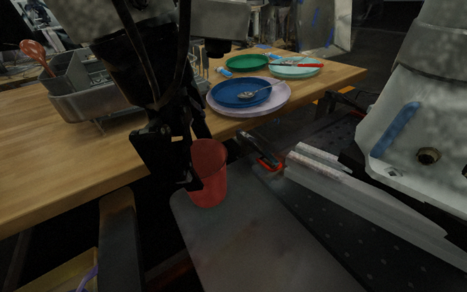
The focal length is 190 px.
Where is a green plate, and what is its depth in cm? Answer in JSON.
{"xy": [241, 60], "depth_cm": 86.4}
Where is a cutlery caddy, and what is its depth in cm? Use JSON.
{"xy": [70, 69], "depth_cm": 45.2}
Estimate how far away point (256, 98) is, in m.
0.557
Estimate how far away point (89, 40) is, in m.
0.133
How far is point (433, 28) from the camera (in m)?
0.160
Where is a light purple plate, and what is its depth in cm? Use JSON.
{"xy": [280, 95], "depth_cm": 56.1}
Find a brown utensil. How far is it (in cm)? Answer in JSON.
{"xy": [28, 49], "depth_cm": 44.1}
